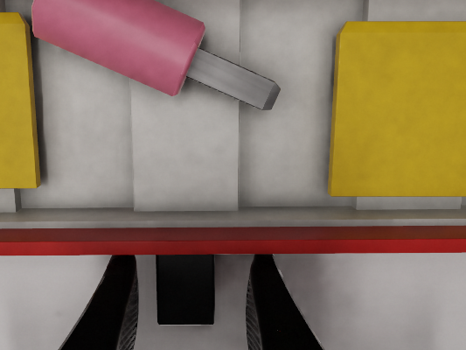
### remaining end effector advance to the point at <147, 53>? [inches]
0.5 inches

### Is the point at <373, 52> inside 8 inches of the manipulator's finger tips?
yep

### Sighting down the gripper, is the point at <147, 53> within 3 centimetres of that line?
nope

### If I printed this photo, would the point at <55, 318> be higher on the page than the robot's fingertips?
nope

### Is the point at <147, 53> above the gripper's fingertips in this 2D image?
yep

